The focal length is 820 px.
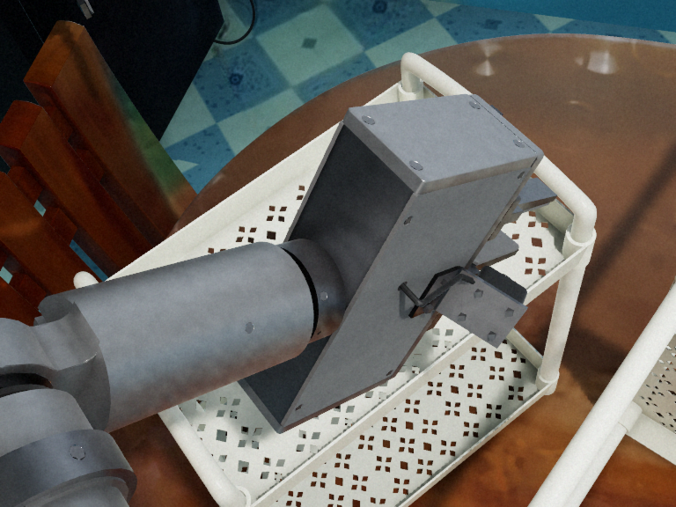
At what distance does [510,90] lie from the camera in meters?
0.97

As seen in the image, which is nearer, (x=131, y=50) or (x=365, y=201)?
(x=365, y=201)

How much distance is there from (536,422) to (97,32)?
1303 mm

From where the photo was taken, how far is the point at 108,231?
87.5 centimetres

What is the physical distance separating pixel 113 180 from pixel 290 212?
0.35m

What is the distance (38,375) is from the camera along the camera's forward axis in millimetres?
235

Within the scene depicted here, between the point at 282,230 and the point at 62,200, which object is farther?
the point at 62,200

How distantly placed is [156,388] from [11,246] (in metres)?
0.54

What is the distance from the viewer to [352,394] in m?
0.40

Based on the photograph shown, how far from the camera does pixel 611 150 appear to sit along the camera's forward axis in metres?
0.91

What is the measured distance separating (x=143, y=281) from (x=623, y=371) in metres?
0.32

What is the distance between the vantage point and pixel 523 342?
78.2 cm

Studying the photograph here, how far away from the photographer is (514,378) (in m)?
0.79

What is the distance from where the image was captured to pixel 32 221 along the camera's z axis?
0.76 meters

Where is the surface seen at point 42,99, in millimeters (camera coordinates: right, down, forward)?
(-284, -148, 788)

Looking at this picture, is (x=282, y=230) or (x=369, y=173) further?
(x=282, y=230)

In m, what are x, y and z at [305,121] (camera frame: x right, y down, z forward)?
(-0.039, -0.160, 0.990)
